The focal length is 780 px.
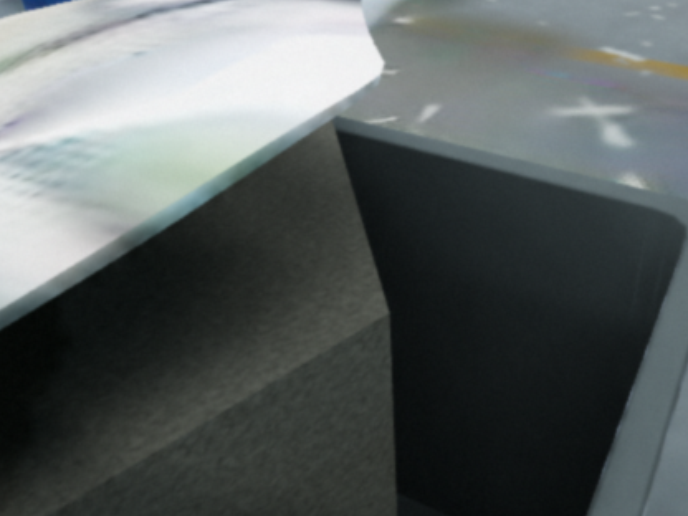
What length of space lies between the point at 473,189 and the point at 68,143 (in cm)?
43.2

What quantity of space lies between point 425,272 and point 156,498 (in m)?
0.466

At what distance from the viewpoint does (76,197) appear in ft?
0.678

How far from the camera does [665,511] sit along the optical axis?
87.9cm

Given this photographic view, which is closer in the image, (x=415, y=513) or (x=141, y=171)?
(x=141, y=171)

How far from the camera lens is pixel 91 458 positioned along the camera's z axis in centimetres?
25.1

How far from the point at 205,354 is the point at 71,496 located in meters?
0.070

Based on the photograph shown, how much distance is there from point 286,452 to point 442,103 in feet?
4.870

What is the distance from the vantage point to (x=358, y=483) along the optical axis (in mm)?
326

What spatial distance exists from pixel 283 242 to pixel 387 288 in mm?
374

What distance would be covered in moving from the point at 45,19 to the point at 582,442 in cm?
58.6

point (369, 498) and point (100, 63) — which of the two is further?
point (369, 498)

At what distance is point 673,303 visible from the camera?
46.1 centimetres

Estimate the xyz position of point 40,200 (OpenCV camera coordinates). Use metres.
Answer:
(-0.078, -0.015, 0.209)

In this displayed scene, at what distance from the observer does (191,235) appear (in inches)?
16.25

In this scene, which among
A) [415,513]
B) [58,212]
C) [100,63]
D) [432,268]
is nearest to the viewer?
[58,212]

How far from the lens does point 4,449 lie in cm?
27.0

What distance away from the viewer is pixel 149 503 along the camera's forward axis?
0.837ft

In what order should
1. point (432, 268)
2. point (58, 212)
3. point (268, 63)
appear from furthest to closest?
1. point (432, 268)
2. point (268, 63)
3. point (58, 212)

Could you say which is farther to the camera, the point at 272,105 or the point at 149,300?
the point at 149,300

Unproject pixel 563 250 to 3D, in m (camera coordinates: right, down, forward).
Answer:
(0.174, -0.006, 0.605)

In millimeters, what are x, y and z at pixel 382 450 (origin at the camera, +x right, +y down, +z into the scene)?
(16, 78, 326)

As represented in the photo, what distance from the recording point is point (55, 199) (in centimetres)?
20.8
